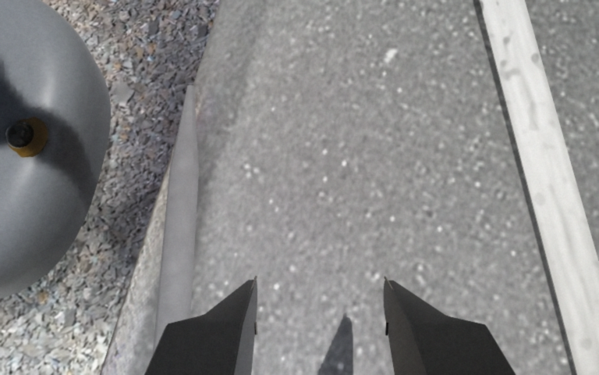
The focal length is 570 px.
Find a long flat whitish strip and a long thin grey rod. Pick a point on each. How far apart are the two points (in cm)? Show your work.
Long flat whitish strip: at (529, 71), depth ≈ 16.6 cm
Long thin grey rod: at (182, 166), depth ≈ 15.4 cm
Difference across the image ≈ 10.2 cm
Depth difference = 16.6 - 15.4 = 1.2 cm
Straight-line distance = √(difference across the image² + depth difference²) = √(10.2² + 1.2²) = 10.3 cm
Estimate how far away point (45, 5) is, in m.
0.986
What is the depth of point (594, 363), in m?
0.146
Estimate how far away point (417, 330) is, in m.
0.091
